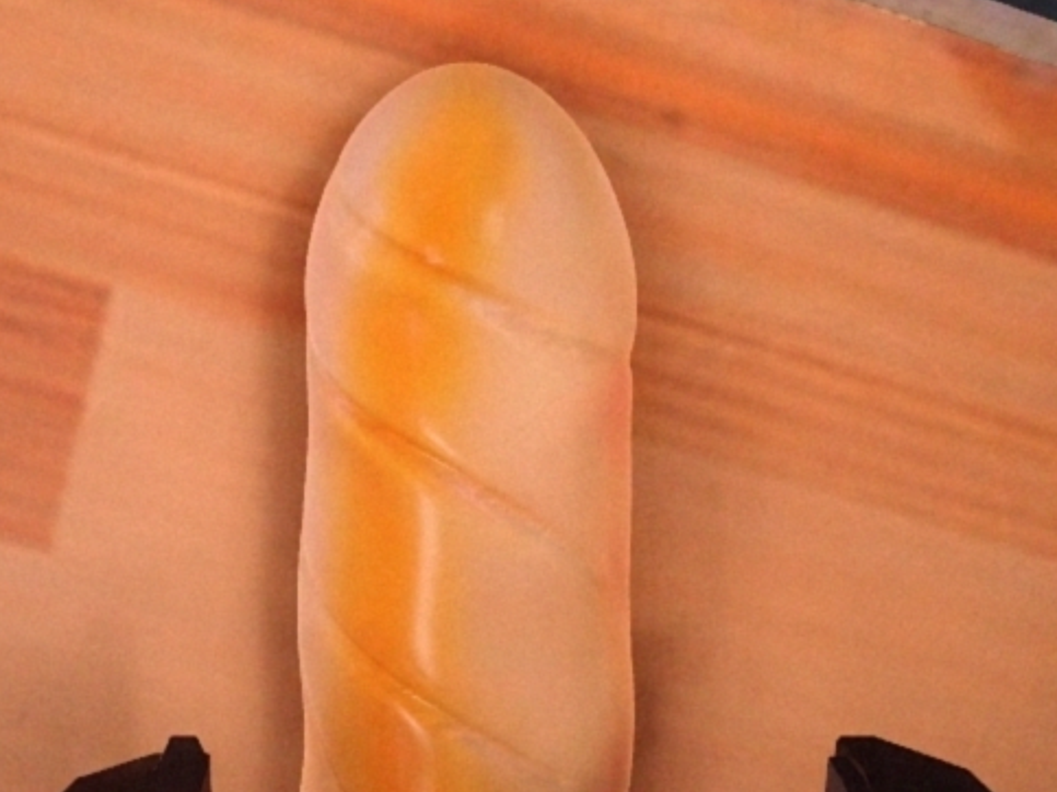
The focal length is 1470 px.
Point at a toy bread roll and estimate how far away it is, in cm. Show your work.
Position in the image: (491, 727)
Endpoints: (304, 496), (630, 501)
Apparent size = √((630 - 304)² + (501 - 496)²) = 326 px
Actual size ≈ 3.0 cm
Distance from the camera = focal length · actual size / apparent size = 1470 · 3.0 / 326 = 13.5 cm
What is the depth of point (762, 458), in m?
0.15
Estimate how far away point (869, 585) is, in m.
0.16
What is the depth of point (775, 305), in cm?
14.8
